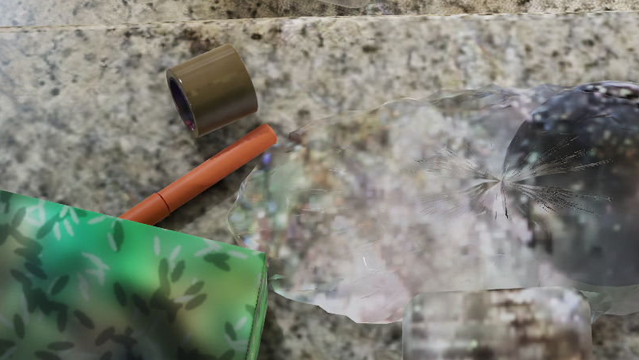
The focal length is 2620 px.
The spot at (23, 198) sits 1.8 metres from the camera.
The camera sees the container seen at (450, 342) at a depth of 1.8 metres.
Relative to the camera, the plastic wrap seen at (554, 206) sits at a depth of 1.8 metres.
